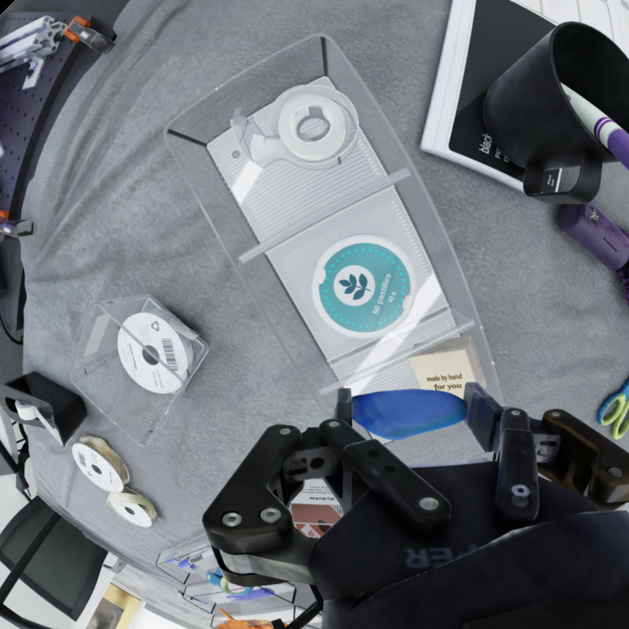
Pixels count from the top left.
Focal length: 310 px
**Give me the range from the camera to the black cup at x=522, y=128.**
~133mm

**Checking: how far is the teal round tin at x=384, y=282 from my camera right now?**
~220mm

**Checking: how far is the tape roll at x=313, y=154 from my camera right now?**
~181mm

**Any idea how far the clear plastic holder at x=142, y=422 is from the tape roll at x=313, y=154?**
~264mm

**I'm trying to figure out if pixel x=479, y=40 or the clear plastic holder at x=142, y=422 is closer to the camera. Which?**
Pixel x=479, y=40

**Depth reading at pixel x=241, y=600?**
~363mm

